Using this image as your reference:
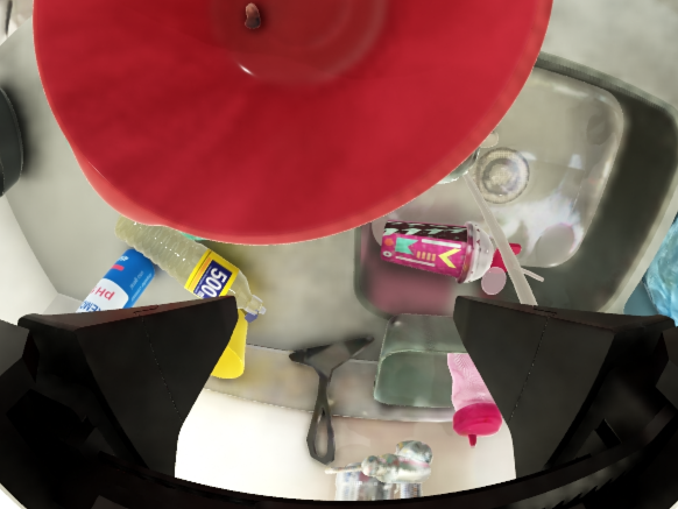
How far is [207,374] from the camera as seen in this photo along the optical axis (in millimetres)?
91

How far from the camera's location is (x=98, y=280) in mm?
477

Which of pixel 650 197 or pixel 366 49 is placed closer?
pixel 366 49

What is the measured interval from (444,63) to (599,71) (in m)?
0.19

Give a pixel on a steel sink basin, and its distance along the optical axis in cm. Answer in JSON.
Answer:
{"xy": [597, 266], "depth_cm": 37.1}

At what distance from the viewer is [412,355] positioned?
0.44m

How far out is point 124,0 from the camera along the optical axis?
126 mm

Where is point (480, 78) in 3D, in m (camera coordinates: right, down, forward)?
(0.060, -0.075, 0.107)

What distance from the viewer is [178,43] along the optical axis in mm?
183

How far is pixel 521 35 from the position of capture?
0.08 m

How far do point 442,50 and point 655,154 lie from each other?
0.36 meters

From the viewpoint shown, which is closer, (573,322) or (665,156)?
(573,322)

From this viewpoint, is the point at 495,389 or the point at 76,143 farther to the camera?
the point at 76,143

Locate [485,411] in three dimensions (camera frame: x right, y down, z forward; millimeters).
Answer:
(159, 174, 283)

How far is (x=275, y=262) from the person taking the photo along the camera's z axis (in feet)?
1.21

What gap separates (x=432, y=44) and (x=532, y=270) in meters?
0.44

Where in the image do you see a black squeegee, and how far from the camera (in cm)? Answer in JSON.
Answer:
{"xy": [340, 351], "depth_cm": 43.5}

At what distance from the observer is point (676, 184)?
0.20 m

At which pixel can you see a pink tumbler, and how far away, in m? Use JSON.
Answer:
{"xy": [436, 246], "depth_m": 0.400}

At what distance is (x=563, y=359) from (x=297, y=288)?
0.35 m
